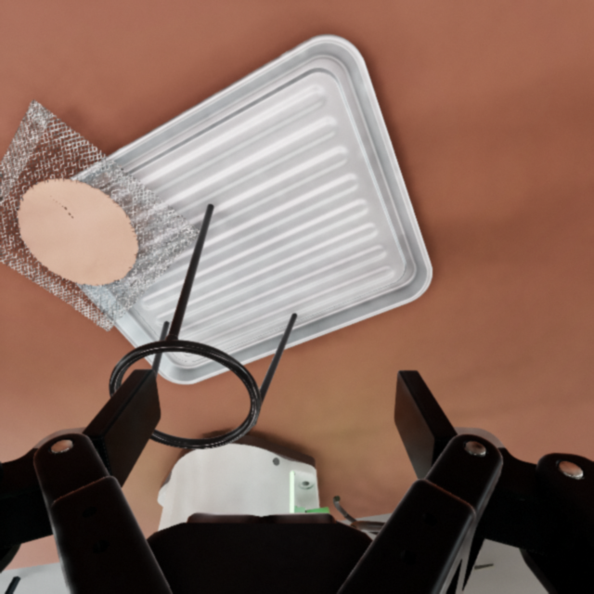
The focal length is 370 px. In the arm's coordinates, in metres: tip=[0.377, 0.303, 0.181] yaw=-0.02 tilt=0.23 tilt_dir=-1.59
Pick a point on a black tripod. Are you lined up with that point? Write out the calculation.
Black tripod: at (173, 342)
Going straight down, the gripper lands at: (286, 227)
Gap right in the image: about -0.053 m
Gap up in the image: about -0.010 m
Image right, in the arm's axes = (cos(yaw), sin(yaw)) = (cos(-0.02), sin(-0.02)) = (1.000, -0.020)
Image up, in the arm's axes = (-sin(yaw), cos(yaw)) = (0.020, 1.000)
Move = gap right * image right + gap up * image up = -0.053 * (1.000, -0.020) + (-0.010) * (0.020, 1.000) = (-0.053, -0.009) m
Target = tip + move = (0.377, 0.303) + (-0.053, -0.009) = (0.324, 0.294) m
Length of the move = sqrt((-0.053)^2 + (-0.009)^2) = 0.054 m
Lined up (within 0.02 m)? 0.054 >= 0.02, so no
